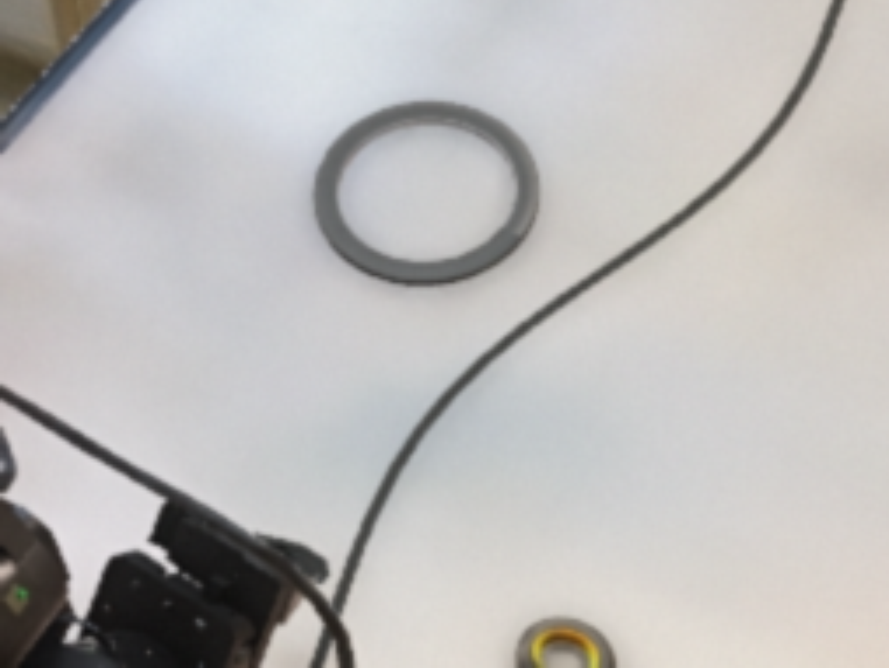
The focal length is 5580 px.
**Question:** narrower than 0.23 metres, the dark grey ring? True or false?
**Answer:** true

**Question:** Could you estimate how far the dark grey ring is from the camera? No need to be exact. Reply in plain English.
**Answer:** Approximately 2.4 metres.

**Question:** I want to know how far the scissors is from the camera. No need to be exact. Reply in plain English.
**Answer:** 2.3 metres, roughly.

